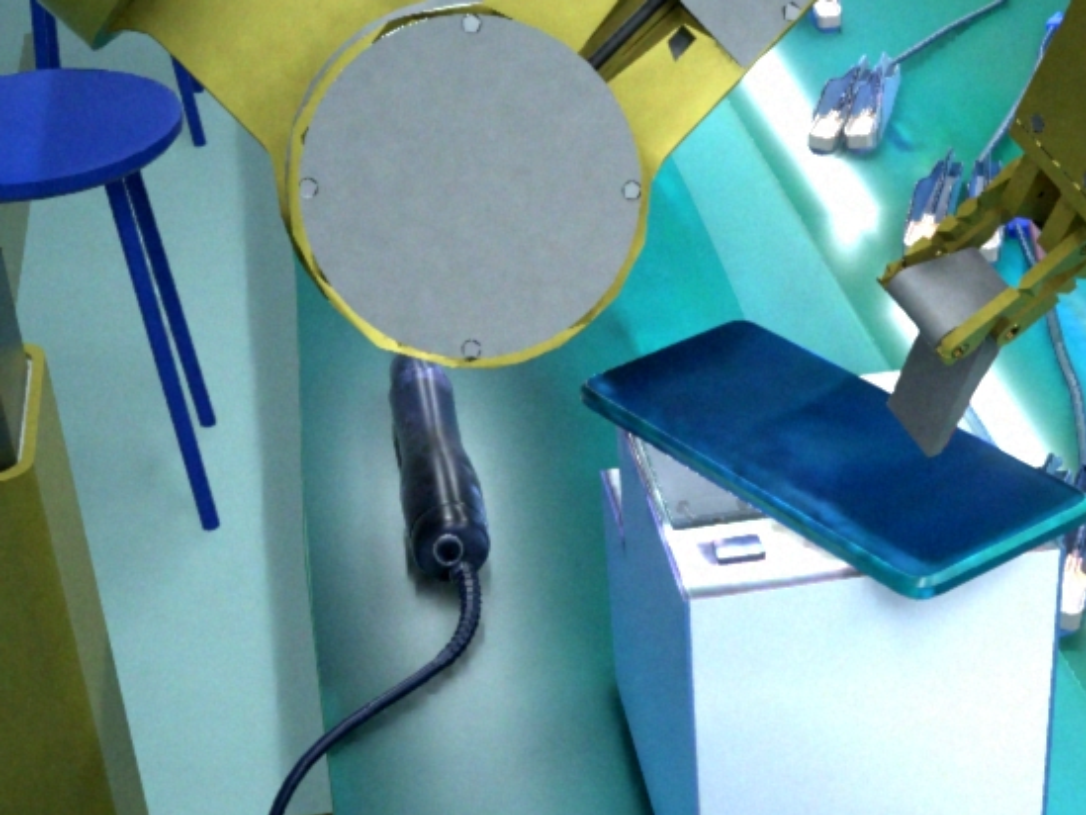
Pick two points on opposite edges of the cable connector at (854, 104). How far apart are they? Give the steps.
Actual size ≈ 4.8 cm
Opposite edges: (821, 91), (888, 118)
Apparent size = √((888 − 821)² + (118 − 91)²) = 72 px
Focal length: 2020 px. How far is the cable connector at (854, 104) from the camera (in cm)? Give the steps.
Distance from the camera = focal length × actual size ÷ apparent size = 2020 × 4.8 ÷ 72 = 134.7 cm
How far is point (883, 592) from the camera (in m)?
0.651
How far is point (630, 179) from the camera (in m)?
0.414
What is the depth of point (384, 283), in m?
0.412
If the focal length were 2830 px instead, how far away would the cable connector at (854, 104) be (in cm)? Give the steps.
Distance from the camera = focal length × actual size ÷ apparent size = 2830 × 4.8 ÷ 72 = 188.7 cm
